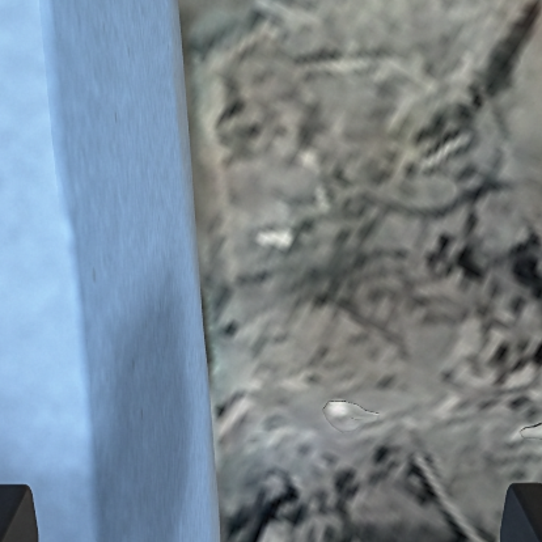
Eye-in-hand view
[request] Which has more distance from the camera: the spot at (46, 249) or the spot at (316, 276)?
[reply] the spot at (316, 276)
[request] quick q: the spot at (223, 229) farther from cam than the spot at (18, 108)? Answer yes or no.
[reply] yes
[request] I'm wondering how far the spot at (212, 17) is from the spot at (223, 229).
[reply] 0.08 m
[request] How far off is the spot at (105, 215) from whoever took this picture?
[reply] 0.17 m
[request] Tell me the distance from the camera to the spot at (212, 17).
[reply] 0.33 m
